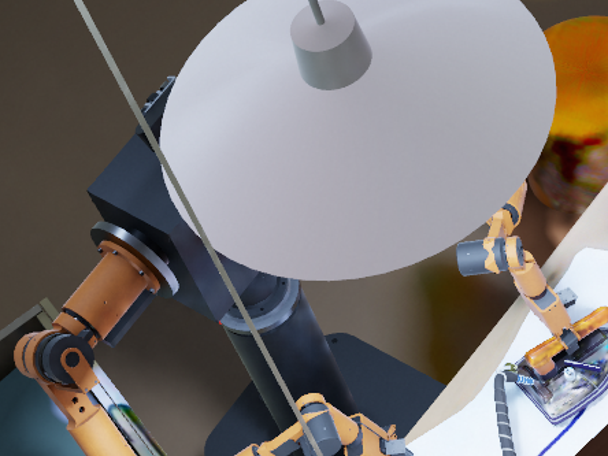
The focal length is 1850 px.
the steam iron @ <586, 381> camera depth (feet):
10.5
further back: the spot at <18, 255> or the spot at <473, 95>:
spot at <18, 255>
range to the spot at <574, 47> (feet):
13.1
